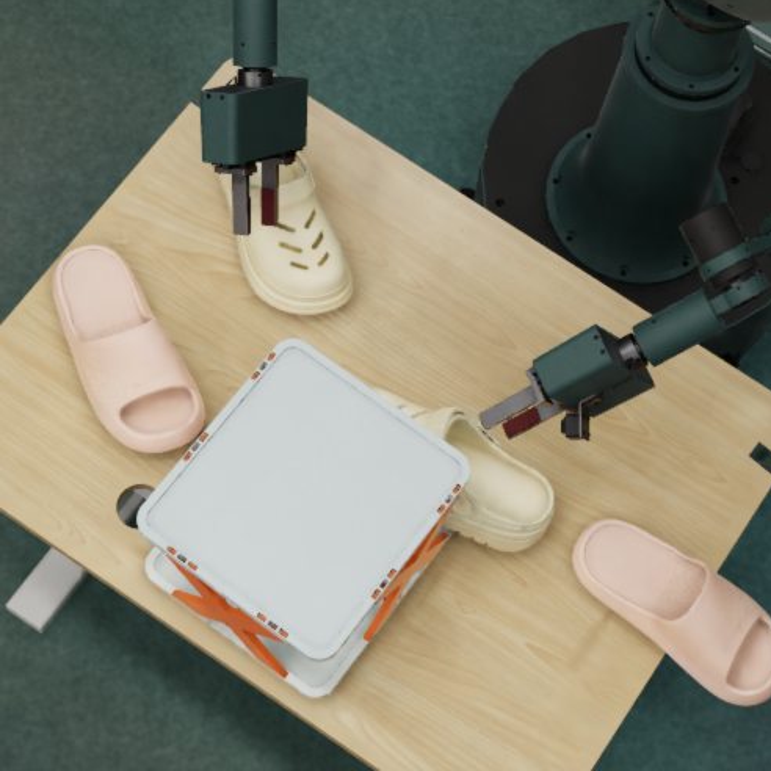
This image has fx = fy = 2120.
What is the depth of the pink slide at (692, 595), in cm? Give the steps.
Actual size ≈ 10.1 cm
Edge pixels: (654, 642), (714, 570)
Size in pixels = √((714 - 654)² + (642 - 570)²) = 94 px
Depth = focal length · actual size / size in pixels = 2120 · 10.1 / 94 = 227.8 cm
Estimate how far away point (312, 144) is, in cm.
248.3
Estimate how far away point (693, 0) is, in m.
2.353
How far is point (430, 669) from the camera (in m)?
2.242
